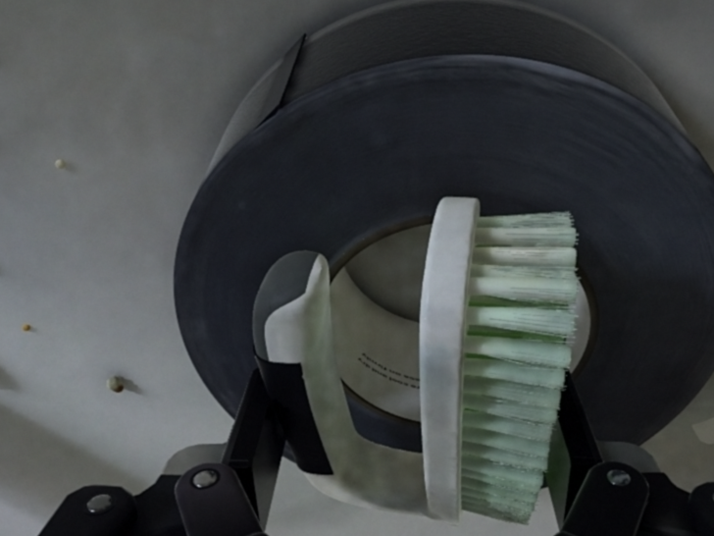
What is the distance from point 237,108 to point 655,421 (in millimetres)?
156

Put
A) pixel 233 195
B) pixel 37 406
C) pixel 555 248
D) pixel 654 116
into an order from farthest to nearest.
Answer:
pixel 37 406, pixel 233 195, pixel 654 116, pixel 555 248

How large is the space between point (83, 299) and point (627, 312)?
0.611 ft

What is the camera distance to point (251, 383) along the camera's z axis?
16.9 cm

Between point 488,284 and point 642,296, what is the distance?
0.250 ft

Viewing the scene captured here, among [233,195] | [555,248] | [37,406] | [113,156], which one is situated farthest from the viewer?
[37,406]

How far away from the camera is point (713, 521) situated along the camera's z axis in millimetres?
118

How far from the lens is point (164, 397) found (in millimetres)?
286

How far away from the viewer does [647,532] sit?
0.412 ft

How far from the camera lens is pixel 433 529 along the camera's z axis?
33.0cm

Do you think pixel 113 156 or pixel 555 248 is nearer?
pixel 555 248

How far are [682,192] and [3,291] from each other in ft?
0.74

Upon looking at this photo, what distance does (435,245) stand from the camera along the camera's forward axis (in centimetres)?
12.8

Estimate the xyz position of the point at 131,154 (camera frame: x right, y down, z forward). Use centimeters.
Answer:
(-6.8, -3.4, 22.2)

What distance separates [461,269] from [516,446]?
0.05 meters

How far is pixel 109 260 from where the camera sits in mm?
247

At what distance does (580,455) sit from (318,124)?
3.59 inches

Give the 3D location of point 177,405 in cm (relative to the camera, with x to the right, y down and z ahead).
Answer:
(-7.3, 5.7, 28.9)

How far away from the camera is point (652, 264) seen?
0.17m

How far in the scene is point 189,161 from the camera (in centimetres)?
22.2

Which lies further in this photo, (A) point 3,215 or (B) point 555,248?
(A) point 3,215

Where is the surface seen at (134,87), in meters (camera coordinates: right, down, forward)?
(-0.063, -0.051, 0.209)

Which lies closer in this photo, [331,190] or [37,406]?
[331,190]
